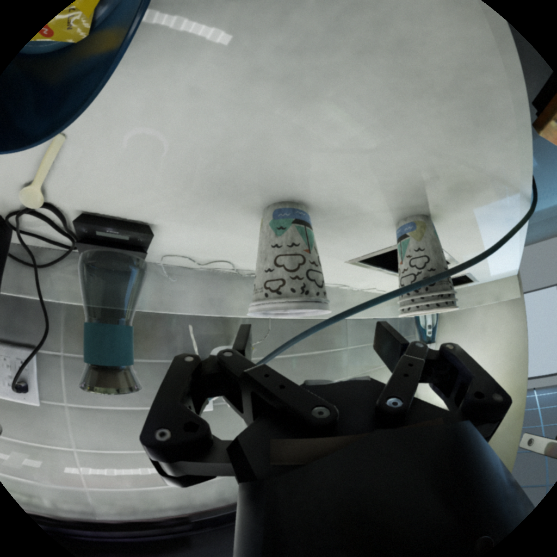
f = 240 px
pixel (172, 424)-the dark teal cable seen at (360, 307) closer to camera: Pixel (172, 424)
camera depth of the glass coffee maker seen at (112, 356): 28 centimetres
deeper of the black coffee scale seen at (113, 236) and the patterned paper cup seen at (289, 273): The black coffee scale
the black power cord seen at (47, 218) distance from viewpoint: 21 centimetres
